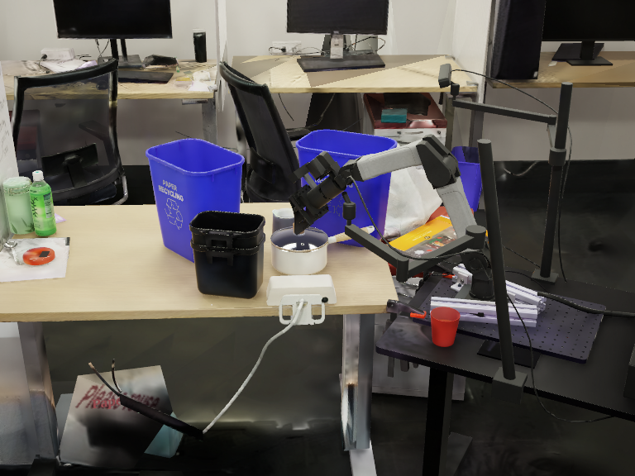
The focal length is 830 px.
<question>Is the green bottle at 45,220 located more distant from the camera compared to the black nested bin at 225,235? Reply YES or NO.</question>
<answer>YES.</answer>
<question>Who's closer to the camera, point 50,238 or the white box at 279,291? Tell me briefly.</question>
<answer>It's the white box at 279,291.</answer>
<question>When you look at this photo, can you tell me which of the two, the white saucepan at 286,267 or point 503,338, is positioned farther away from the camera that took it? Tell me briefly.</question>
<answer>My answer is the white saucepan at 286,267.</answer>
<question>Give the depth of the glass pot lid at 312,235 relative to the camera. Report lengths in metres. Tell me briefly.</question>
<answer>About 2.43 m.</answer>
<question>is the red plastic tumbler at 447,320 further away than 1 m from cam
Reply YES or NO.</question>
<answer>YES.</answer>
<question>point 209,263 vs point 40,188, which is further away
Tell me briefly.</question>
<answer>My answer is point 40,188.</answer>
